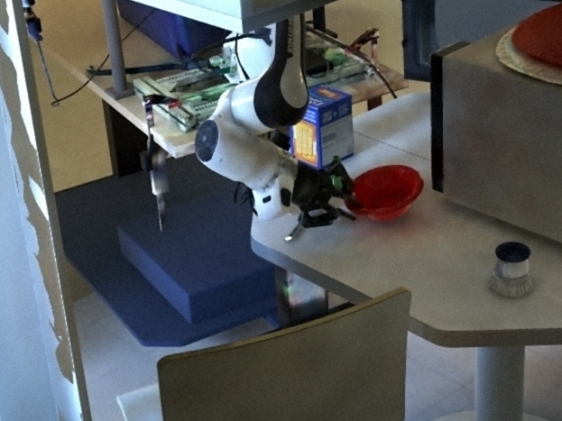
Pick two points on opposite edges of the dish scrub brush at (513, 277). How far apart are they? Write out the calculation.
Actual size ≈ 6.1 cm
Endpoints: (491, 276), (529, 278)
Apparent size = sqrt((529 - 491)^2 + (278 - 276)^2) = 38 px
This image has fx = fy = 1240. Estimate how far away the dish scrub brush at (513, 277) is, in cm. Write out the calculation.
Depth = focal length * actual size / apparent size = 1240 * 6.1 / 38 = 199.1 cm
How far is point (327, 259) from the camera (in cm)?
219.4
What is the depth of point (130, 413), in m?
2.25
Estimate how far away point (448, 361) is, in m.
3.12
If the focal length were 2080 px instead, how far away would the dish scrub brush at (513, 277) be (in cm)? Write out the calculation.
Depth = focal length * actual size / apparent size = 2080 * 6.1 / 38 = 333.9 cm
